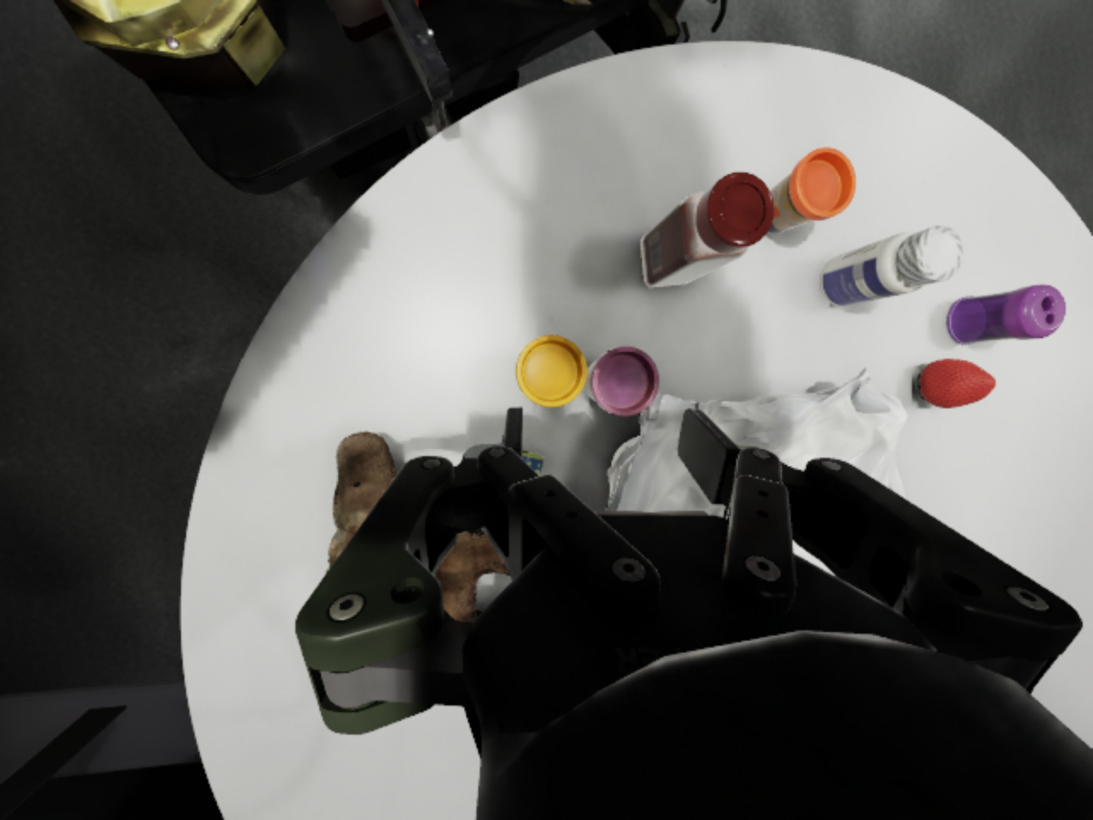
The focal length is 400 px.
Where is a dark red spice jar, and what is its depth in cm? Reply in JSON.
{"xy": [668, 262], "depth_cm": 29.3}
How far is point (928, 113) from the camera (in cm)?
37.1
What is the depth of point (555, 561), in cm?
8.4
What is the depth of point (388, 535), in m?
0.09
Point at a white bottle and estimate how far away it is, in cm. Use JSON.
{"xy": [865, 270], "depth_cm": 32.2}
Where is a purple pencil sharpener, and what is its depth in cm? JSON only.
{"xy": [986, 316], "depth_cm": 36.0}
